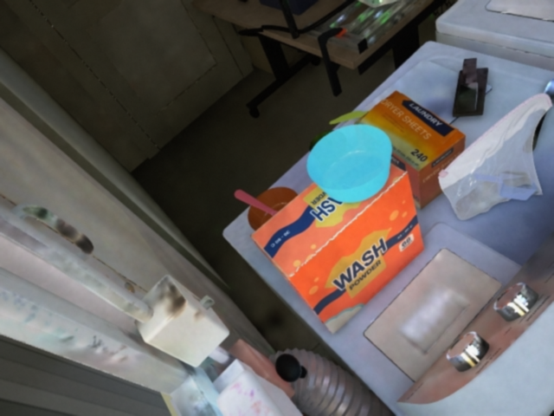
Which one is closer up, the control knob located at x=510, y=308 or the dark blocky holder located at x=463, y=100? the control knob
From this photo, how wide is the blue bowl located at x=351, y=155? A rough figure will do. 5 inches
